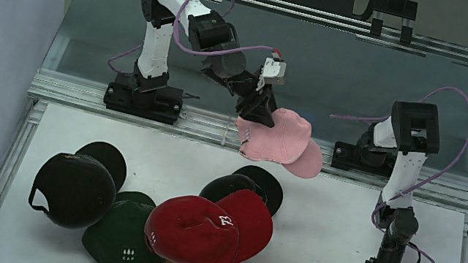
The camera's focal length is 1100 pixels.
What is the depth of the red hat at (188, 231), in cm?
241.3
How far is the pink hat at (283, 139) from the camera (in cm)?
257.1
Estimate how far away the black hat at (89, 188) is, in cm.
246.8
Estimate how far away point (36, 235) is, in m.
2.56
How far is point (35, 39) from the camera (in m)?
2.79
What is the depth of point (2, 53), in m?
2.50
